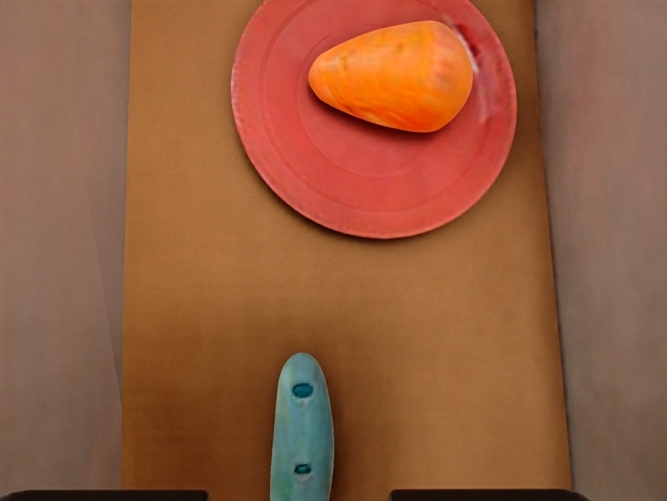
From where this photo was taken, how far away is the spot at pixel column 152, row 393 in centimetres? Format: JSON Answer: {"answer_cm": 16.7}
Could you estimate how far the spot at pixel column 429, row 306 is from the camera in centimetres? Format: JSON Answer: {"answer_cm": 17.6}
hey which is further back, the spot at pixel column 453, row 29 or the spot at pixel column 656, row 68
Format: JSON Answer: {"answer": "spot at pixel column 453, row 29"}
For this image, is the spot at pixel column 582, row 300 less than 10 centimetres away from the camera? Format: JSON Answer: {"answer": false}
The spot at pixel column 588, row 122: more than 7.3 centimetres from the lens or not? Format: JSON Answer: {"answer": true}
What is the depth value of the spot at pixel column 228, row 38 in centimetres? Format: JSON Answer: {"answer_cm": 18.1}
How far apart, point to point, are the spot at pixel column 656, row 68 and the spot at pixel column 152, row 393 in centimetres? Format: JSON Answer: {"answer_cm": 16.8}
